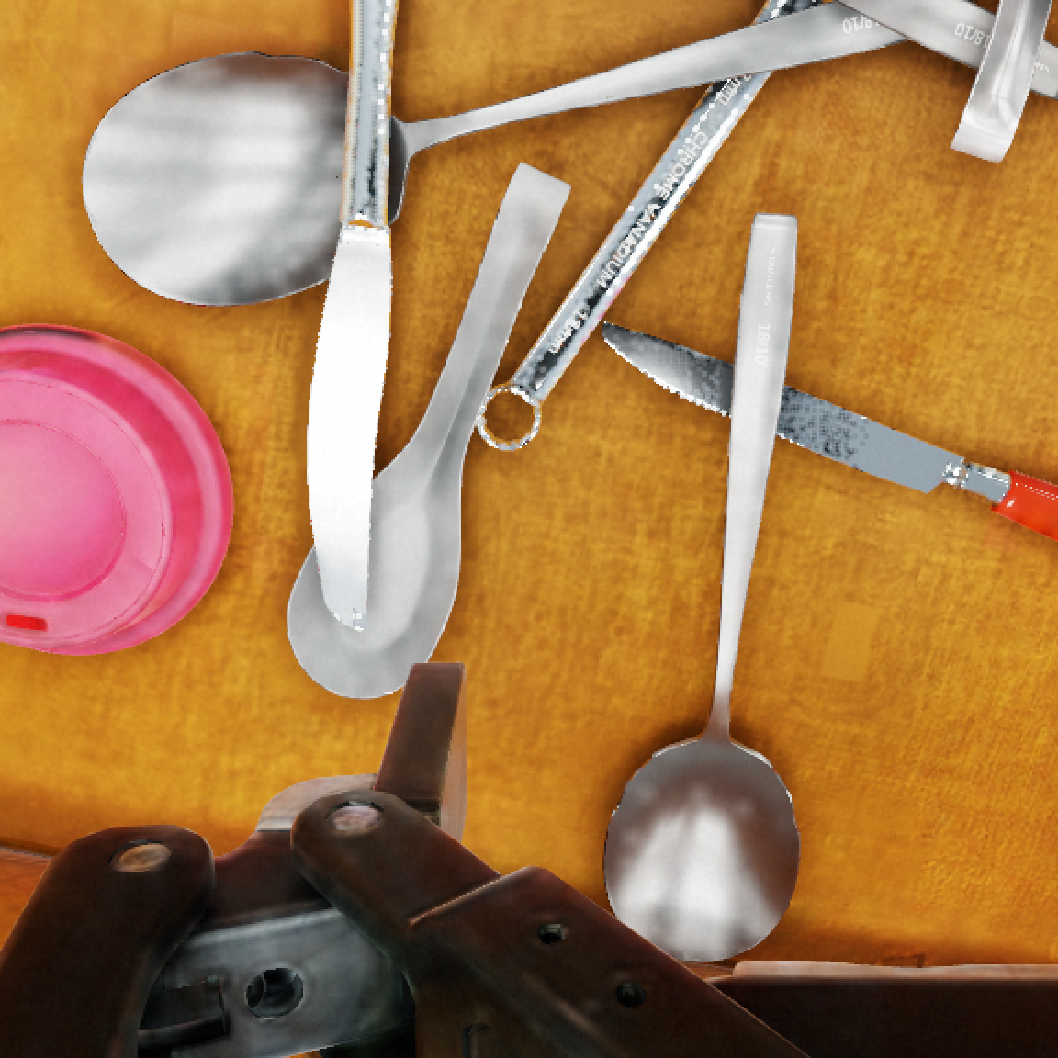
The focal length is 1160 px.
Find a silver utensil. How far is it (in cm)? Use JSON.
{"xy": [728, 886], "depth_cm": 37.8}
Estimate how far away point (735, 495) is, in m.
0.32
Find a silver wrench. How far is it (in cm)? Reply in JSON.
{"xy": [574, 316], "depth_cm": 32.0}
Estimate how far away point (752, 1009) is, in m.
0.09
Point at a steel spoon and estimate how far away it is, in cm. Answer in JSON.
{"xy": [322, 649], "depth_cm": 34.4}
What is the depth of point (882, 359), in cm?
33.2
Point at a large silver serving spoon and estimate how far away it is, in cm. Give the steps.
Location: (250, 228)
Edge pixels: (206, 306), (219, 55)
Size in pixels = sqrt((219 - 206)^2 + (306 - 55)^2) = 251 px
Actual size: about 6.3 cm
Depth = focal length * actual size / size in pixels = 1160 * 6.3 / 251 = 29.1 cm
